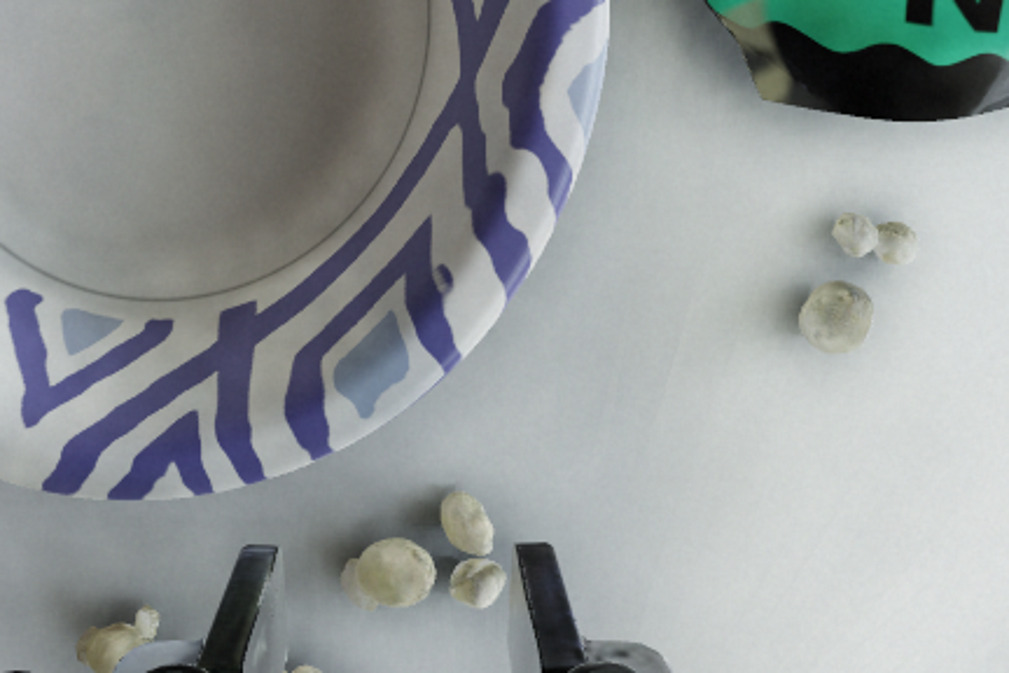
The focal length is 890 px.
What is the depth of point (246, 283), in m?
0.154
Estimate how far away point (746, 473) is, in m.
0.164
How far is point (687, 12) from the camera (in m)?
0.148
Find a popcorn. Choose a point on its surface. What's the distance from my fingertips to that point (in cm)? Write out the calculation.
Where the fingertips would meet: pixel (396, 591), depth ≈ 14.8 cm
Popcorn: pixel (377, 578), depth ≈ 15.6 cm
Forward = object depth − fingertip depth = 15.6 − 14.8 = 0.8 cm
Right of the fingertips ≈ -0.4 cm
Down from the fingertips ≈ 0.0 cm
Total distance = √(forward² + right² + down²) = √(0.8² + (-0.4)² + 0.0²) = 0.9 cm
